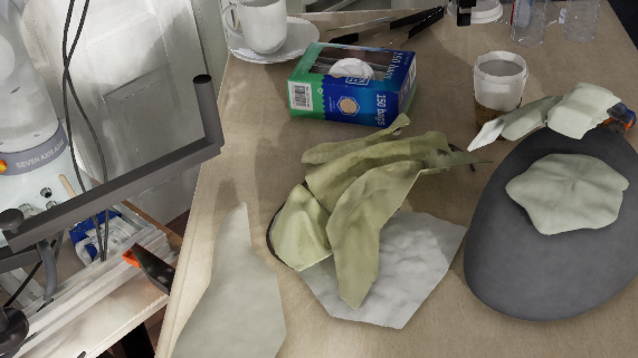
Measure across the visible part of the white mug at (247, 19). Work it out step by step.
Actual span ~ 13.3 cm
Opposite edges: (221, 19), (287, 19)
Span in the image = 287 - 221 = 66 px
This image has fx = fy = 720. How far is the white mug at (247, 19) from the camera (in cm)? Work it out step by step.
Depth = focal length * actual span / span in the image = 720 * 13.3 / 66 = 145.1 cm
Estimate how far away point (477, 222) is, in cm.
88.8
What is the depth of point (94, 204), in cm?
73.7
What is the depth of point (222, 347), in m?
0.864
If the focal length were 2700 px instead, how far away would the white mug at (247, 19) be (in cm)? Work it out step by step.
Depth = focal length * actual span / span in the image = 2700 * 13.3 / 66 = 544.1 cm
